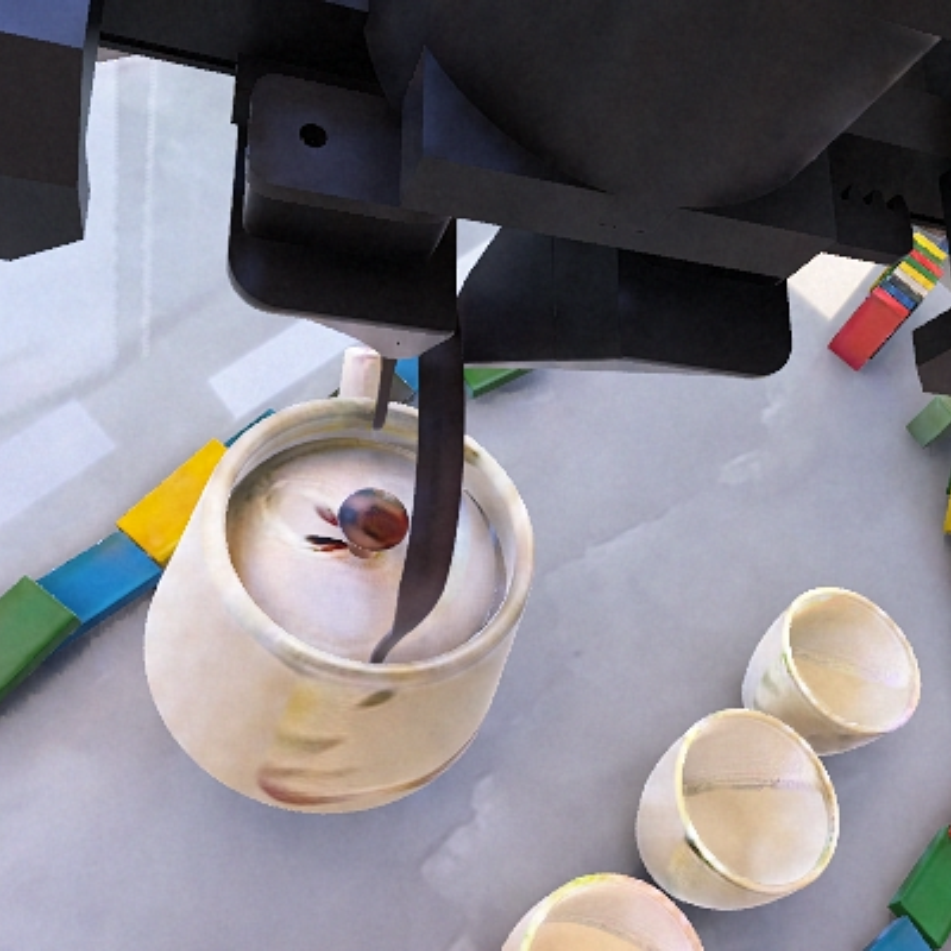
The teapot at pixel <315, 738> has a width of 103 millimetres.
The distance from the camera to the cup at pixel <857, 690> is 399 millimetres.
The teapot at pixel <315, 738> sits 238 millimetres from the camera.
